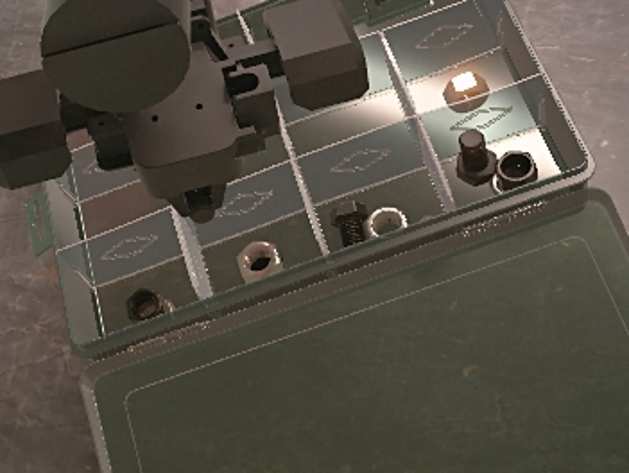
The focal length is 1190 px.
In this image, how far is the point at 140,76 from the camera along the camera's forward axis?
0.451 metres

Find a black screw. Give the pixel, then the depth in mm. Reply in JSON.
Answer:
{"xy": [477, 165], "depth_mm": 689}

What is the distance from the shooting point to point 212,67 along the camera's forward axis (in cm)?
52.6

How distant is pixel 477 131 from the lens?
2.223 feet

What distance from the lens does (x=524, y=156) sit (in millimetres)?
675

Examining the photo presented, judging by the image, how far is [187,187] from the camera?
1.739ft

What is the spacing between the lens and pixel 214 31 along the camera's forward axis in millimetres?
555

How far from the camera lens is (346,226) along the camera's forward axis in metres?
0.687
